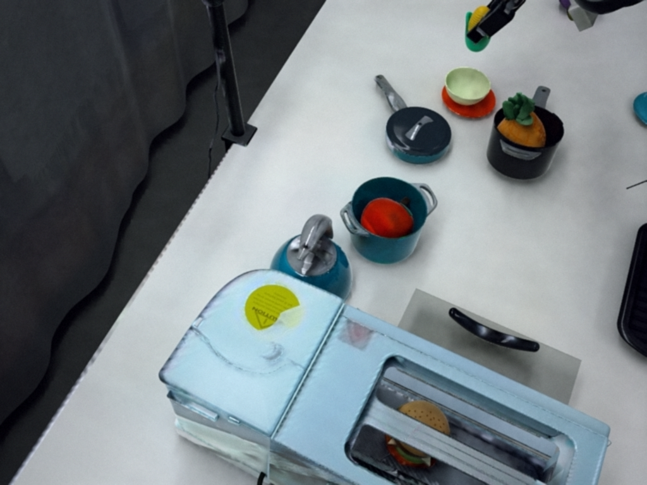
which is nearer, the cookware near (419, 136) or the light blue toaster oven near (301, 374)
Answer: The light blue toaster oven is closest.
Which lies at the greater depth: the point at (493, 454) or the teal pot near (374, 190)?
Answer: The teal pot near (374, 190).
how far away is the point at (202, 53) from the camera in this shot
Measure in inches.
Answer: I'd say 85.5 inches.
the depth at the small frying pan near (392, 148)? Measure in inches.
Answer: 45.2 inches from the camera.
How far from the camera would you say the black saucepan near (513, 167) is? Measure in inches.
Answer: About 43.3 inches from the camera.
From the camera's point of view, is the pale green bowl near (474, 89) or the teal kettle near (315, 226) farther away?
Answer: The pale green bowl, it's more distant.
